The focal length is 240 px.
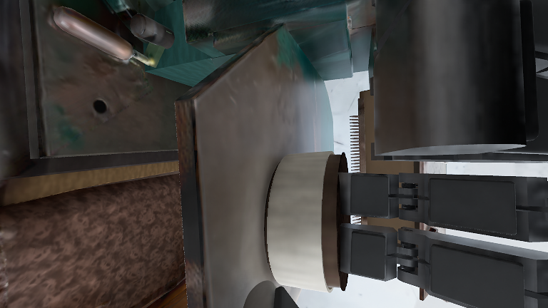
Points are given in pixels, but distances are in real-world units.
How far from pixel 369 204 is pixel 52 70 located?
29.5cm

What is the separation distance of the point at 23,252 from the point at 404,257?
0.985 ft

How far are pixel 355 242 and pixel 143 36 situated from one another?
295 millimetres

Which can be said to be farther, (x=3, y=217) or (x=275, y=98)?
(x=3, y=217)

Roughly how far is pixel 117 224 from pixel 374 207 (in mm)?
311

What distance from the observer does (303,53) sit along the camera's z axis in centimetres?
24.2

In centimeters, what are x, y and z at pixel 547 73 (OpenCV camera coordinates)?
(9.0, -2.6, 7.9)

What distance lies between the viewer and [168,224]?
1.252 ft

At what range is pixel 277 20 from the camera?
7.77 inches

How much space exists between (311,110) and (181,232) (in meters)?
0.305

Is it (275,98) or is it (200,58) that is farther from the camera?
(200,58)

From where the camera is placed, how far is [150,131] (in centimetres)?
32.6

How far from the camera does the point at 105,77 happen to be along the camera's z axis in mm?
271

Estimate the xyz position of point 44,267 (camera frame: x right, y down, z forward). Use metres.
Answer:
(-0.216, 0.107, 0.226)

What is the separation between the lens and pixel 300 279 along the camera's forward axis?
0.437 feet

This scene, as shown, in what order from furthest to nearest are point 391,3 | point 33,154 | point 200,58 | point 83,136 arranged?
1. point 200,58
2. point 83,136
3. point 33,154
4. point 391,3

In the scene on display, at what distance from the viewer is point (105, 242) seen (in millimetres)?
284

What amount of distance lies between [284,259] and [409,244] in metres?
0.064

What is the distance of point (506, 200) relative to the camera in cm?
9.3

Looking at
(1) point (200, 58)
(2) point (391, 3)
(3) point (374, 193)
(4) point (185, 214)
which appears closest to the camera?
(2) point (391, 3)

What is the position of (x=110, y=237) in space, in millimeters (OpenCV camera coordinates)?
(-199, 101, 291)

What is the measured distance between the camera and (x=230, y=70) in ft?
0.359

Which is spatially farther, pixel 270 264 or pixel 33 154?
pixel 33 154
